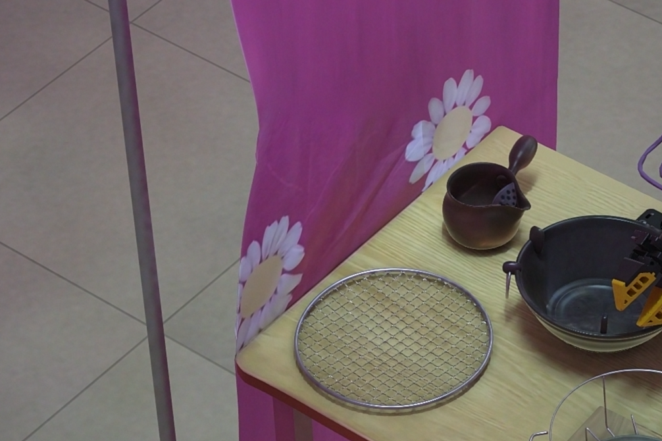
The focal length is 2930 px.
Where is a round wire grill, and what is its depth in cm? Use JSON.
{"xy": [338, 396], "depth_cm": 381.1}
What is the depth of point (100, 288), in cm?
506.8
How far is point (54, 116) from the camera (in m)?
5.412
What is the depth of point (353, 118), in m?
3.881
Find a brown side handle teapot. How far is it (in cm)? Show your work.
Position in the image: (491, 197)
Opposite edges: (446, 185), (523, 194)
Size in the image = √((523 - 446)² + (194 - 185)²) = 78 px
Actual size ≈ 10.7 cm
Depth = focal length × actual size / size in the image = 2930 × 10.7 / 78 = 401.9 cm
